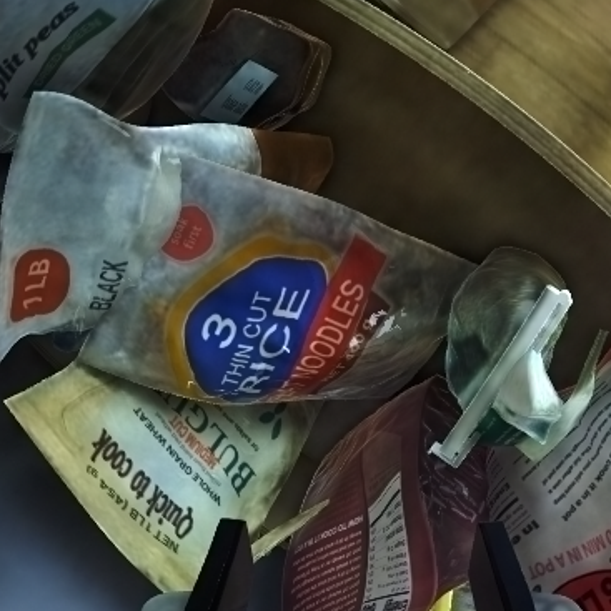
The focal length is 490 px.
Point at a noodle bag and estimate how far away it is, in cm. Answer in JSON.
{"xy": [220, 287], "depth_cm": 23.0}
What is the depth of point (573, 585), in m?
0.216
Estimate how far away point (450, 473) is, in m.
0.288
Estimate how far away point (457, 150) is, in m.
0.284
